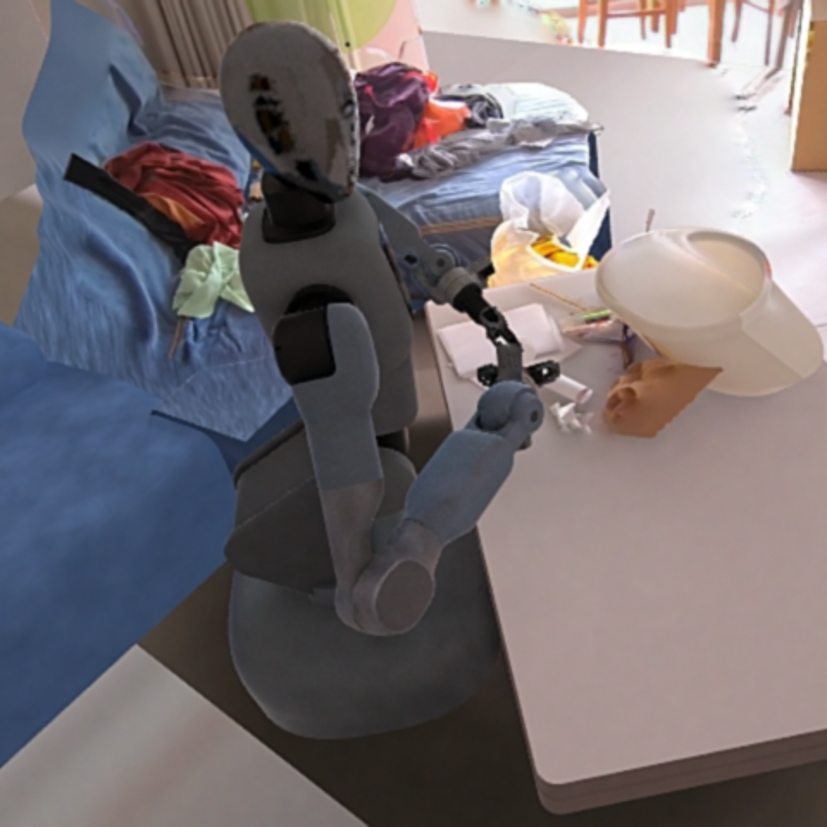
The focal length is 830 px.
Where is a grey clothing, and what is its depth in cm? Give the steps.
Pixel: (457, 149)
Edge pixels: (400, 165), (579, 118)
Apparent size = √((579 − 400)² + (165 − 118)²) = 185 px
Actual size ≈ 63.2 cm
Depth = focal length × actual size ÷ apparent size = 830 × 63.2 ÷ 185 = 283.5 cm
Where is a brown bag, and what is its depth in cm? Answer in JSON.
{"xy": [659, 398], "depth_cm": 161.3}
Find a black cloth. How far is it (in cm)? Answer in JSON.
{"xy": [133, 205], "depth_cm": 238.8}
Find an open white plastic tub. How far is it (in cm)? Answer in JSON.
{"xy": [738, 310], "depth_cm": 178.3}
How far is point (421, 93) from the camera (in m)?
2.760
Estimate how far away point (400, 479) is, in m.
1.398
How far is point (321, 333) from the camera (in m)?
1.064
